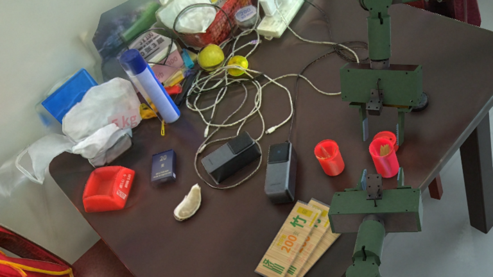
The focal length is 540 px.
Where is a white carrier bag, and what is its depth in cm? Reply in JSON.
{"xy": [61, 143], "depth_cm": 140.7}
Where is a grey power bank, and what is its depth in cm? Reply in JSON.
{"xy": [287, 156], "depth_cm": 117.8}
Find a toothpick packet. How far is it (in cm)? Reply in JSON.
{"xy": [300, 220], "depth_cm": 111.2}
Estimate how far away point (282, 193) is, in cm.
114.1
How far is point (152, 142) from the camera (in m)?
1.443
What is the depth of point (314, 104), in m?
1.310
